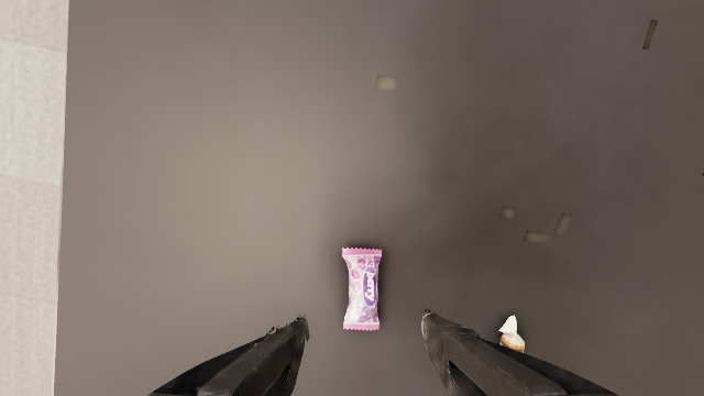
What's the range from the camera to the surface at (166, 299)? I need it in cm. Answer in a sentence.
The surface at (166, 299) lies at roughly 17.5 cm from the camera.
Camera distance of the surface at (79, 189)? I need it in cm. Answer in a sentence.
From the lens, the surface at (79, 189) is about 16.4 cm away.
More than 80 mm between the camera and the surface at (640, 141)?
Yes
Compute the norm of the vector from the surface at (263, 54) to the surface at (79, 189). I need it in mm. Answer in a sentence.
The segment joining the surface at (263, 54) and the surface at (79, 189) has a length of 160 mm.
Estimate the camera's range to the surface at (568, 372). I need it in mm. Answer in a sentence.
The surface at (568, 372) appears at a camera distance of 66 mm.
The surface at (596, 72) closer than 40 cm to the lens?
Yes
